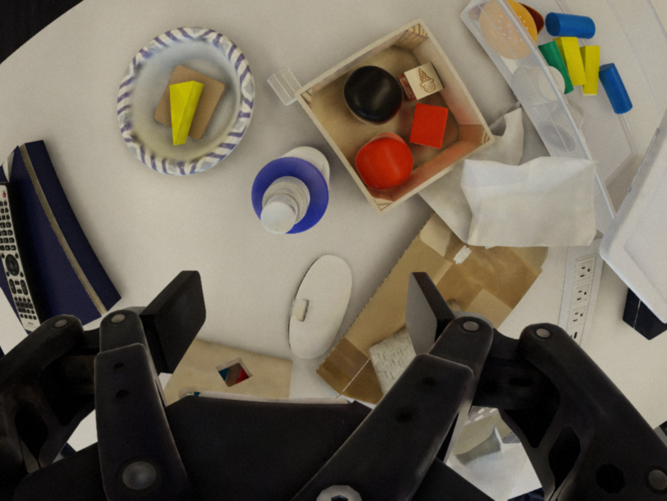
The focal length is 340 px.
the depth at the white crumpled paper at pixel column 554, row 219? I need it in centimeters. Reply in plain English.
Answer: Depth: 24.1 centimeters.
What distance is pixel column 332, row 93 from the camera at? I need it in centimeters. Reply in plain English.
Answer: The camera is 31.2 centimeters from pixel column 332, row 93.
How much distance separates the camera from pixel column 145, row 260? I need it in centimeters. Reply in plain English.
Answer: 37.1 centimeters.
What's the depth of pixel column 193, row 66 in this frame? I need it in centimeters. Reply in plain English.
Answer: 29.6 centimeters, roughly.
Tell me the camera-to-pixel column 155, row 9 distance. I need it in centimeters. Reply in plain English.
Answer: I'd estimate 27.0 centimeters.
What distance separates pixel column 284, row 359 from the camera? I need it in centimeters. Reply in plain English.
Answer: Estimated at 42.0 centimeters.
